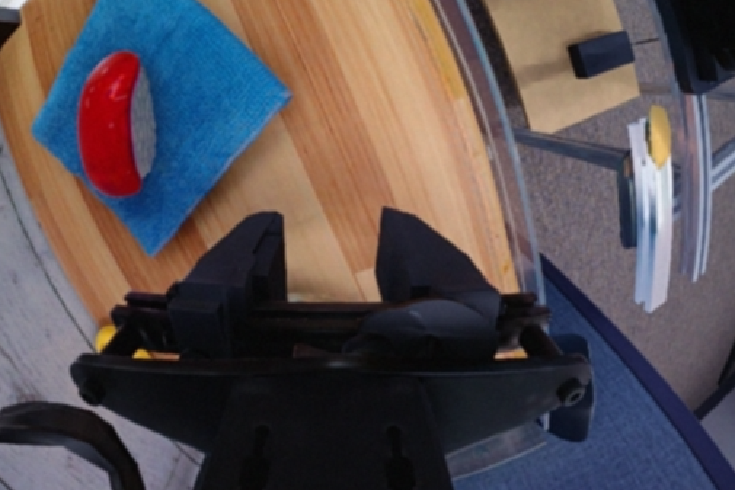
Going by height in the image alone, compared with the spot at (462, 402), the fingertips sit higher.
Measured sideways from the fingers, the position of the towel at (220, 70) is 42 millimetres left.
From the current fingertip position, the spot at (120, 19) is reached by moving 91 millimetres left, 91 millimetres up and 31 millimetres forward.
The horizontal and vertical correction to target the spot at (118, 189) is 84 millimetres left and 19 millimetres up.
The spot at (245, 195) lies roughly 57 millimetres from the fingertips.
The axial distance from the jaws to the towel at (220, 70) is 27 millimetres.
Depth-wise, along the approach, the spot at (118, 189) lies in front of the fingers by 14 millimetres.
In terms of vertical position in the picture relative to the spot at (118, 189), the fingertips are further down.
